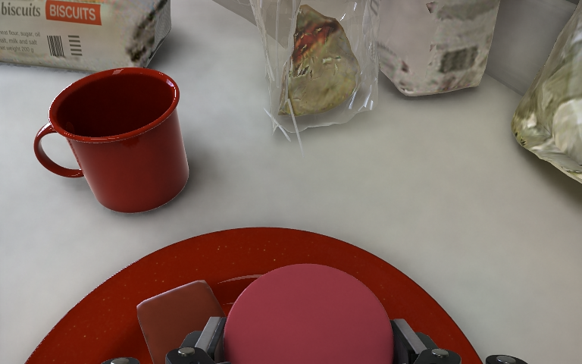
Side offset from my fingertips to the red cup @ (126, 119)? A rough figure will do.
Best guess: 0.15 m to the left.
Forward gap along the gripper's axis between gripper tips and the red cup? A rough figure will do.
The red cup: 0.19 m.
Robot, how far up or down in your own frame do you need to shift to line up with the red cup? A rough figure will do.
Around 0.12 m up, I think.
